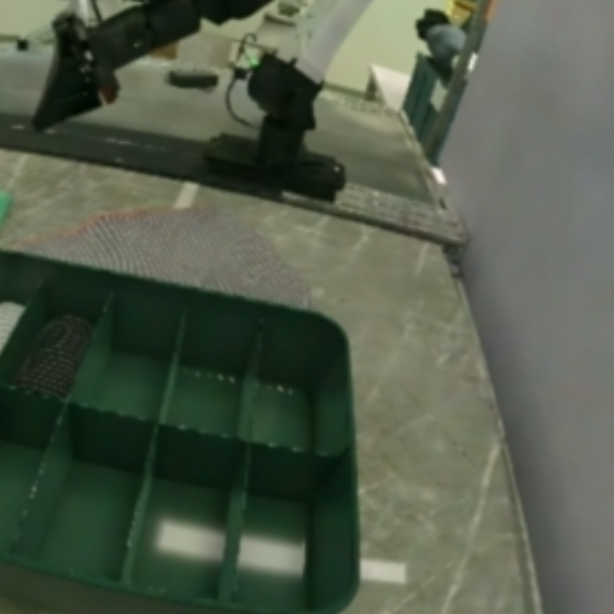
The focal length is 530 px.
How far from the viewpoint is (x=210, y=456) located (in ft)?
1.105

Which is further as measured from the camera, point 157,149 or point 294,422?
point 157,149

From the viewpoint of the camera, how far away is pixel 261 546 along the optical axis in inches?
13.31

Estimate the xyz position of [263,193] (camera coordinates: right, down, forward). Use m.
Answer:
(-0.057, -0.155, 0.712)

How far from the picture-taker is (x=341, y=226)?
69.6 centimetres

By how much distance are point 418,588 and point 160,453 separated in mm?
210

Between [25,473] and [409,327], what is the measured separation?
40.4cm

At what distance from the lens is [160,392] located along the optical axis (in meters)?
0.415

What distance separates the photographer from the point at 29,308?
1.190 feet

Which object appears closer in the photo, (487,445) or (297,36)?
(487,445)

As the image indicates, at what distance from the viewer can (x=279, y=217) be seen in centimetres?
67.4

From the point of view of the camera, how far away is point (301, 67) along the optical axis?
2.016ft

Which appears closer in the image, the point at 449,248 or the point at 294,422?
the point at 294,422

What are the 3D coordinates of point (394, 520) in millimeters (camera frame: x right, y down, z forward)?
(70, 162, 384)

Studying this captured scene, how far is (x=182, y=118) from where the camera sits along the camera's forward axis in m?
0.857

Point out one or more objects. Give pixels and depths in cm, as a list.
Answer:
- dark green divided box (204, 524): 33.9 cm

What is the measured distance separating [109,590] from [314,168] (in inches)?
24.63

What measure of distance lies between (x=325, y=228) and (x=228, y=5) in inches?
11.93
